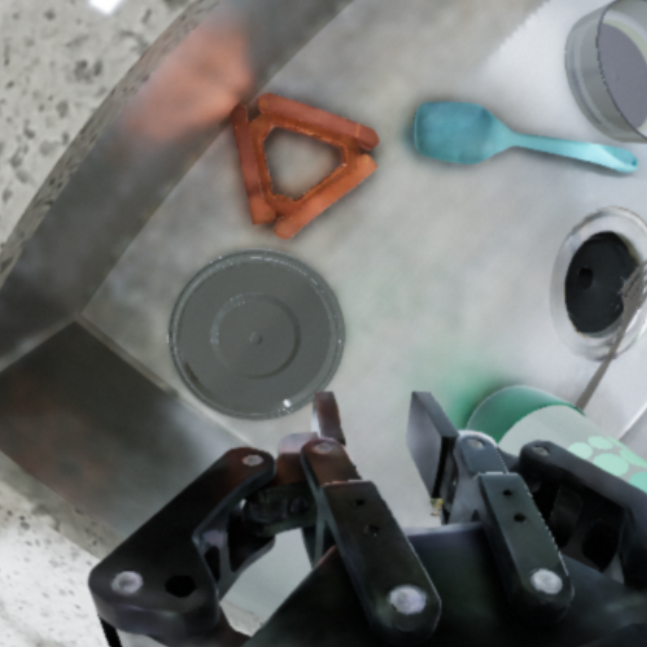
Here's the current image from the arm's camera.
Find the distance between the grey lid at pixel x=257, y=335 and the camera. 279 millimeters
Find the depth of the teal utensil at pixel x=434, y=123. 262 millimeters
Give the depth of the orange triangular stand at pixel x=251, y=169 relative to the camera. 246 millimeters
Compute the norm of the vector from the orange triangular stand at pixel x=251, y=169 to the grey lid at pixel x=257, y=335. 97 millimeters
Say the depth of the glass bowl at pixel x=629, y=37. 249 millimeters
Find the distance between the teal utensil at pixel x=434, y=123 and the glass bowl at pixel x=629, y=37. 179 millimeters
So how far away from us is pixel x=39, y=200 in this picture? 116 millimeters
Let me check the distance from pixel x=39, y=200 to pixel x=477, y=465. 141 millimeters
